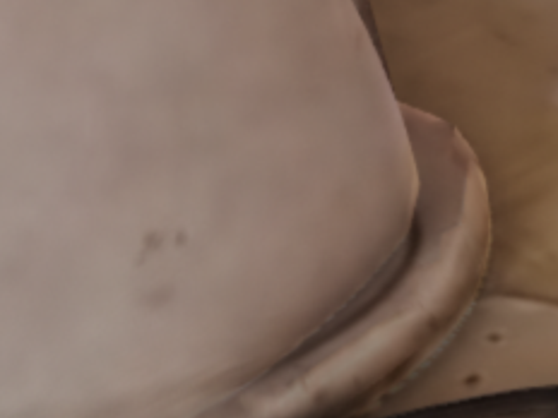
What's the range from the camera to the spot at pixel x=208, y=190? Roughly 19.6 cm.
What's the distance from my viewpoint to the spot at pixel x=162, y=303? Roughly 19.6 cm.
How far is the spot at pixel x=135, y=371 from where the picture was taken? Roughly 19.7 cm.
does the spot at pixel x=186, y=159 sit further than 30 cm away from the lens No.
